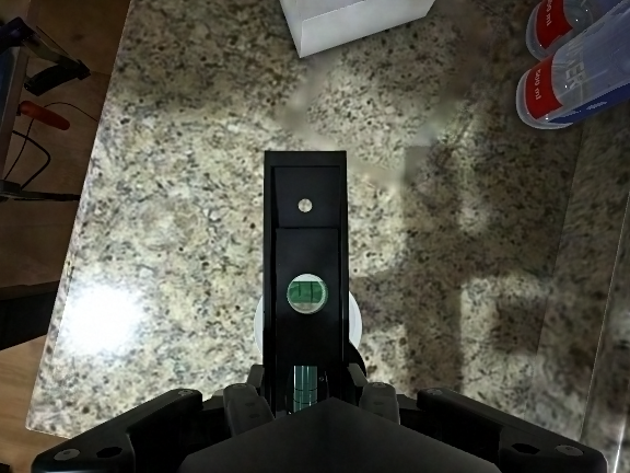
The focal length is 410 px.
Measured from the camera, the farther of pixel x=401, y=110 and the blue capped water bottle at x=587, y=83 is pixel x=401, y=110.
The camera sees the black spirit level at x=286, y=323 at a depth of 185 mm.
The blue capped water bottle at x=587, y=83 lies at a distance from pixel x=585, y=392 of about 247 mm.
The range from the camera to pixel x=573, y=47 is 336 mm.
